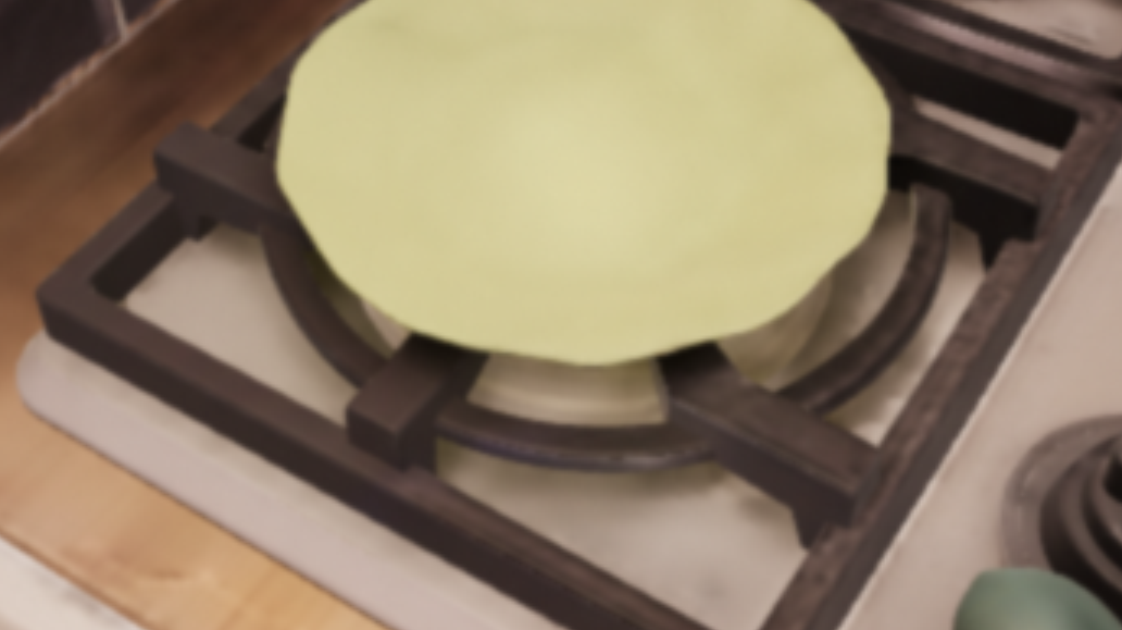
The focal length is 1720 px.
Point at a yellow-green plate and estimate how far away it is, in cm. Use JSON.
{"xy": [673, 138], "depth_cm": 27.8}
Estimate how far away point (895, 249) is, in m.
0.293
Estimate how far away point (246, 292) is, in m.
0.295
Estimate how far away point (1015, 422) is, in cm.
26.8
